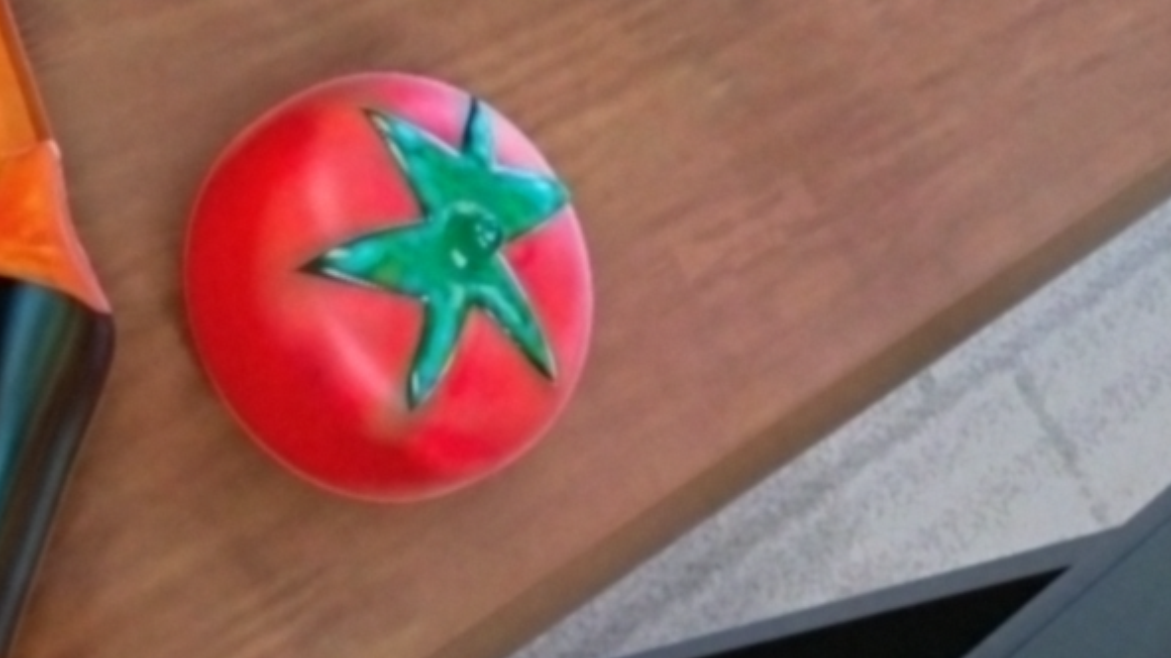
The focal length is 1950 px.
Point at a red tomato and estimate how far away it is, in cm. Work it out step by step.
Position in the image: (321, 230)
Edges: (257, 120), (520, 453)
Size in pixels = √((520 − 257)² + (453 − 120)²) = 424 px
Actual size ≈ 5.7 cm
Depth = focal length × actual size / size in pixels = 1950 × 5.7 / 424 = 26.2 cm
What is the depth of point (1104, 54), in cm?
40.2
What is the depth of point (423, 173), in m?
0.259
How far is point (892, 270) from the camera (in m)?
0.355
